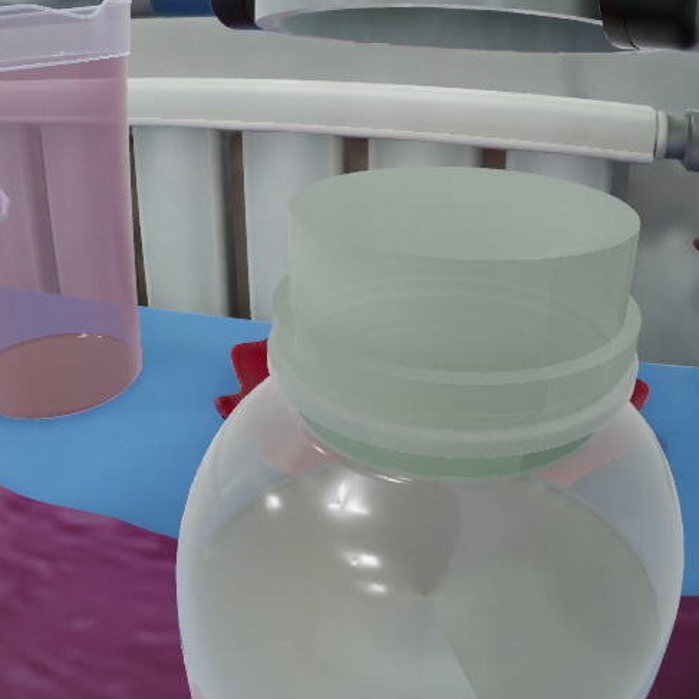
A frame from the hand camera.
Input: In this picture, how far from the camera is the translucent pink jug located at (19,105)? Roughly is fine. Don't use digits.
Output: twenty-seven centimetres
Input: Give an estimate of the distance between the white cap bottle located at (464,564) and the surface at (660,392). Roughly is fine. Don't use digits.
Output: thirty-five centimetres
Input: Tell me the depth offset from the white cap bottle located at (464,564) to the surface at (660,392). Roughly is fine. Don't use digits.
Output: thirty-one centimetres
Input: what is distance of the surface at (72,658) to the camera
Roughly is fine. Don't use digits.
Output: twenty-one centimetres
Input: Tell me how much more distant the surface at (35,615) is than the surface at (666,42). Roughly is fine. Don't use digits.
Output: nineteen centimetres
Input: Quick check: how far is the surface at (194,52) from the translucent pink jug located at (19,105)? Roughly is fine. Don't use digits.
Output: twenty-four centimetres
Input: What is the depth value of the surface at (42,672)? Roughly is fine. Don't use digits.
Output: twenty centimetres
